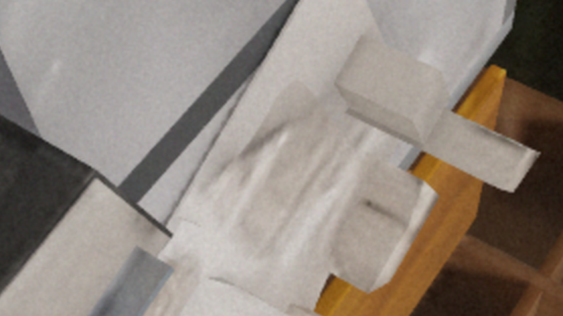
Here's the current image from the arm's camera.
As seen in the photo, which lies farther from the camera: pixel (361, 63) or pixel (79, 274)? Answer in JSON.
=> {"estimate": "pixel (361, 63)"}
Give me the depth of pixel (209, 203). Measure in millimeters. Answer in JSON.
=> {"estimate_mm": 1150}
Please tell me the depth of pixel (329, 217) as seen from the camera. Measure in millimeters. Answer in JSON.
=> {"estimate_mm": 1479}
